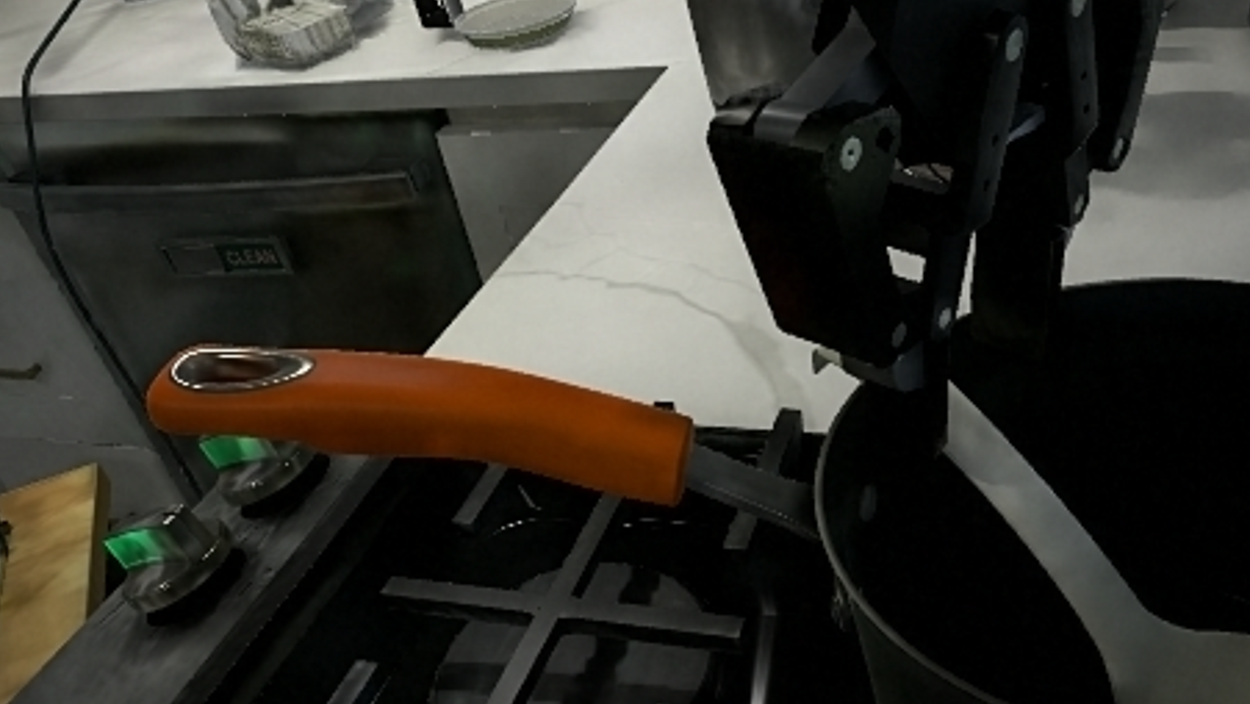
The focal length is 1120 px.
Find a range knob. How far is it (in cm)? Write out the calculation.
Location: (162, 547)
Edge pixels: (125, 569), (231, 532)
Apparent span = √((231 − 125)² + (569 − 532)²) = 112 px
Real span ≈ 5.2 cm
Distance = focal length × real span / apparent span = 1120 × 5.2 / 112 = 52.0 cm
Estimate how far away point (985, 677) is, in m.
0.364
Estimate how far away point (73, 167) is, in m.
1.299
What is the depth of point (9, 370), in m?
1.538
